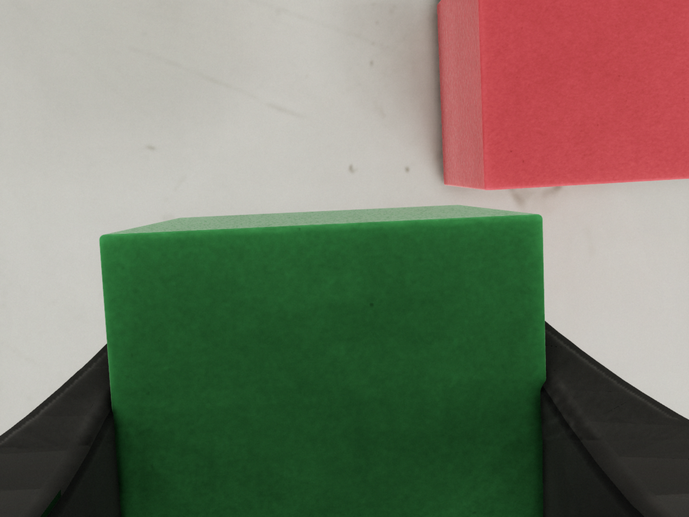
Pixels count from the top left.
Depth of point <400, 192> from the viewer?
21.8 centimetres
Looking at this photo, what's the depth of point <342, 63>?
21.3 centimetres
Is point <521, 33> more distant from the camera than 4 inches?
yes
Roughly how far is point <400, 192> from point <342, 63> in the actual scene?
3.9 centimetres
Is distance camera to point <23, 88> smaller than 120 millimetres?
no
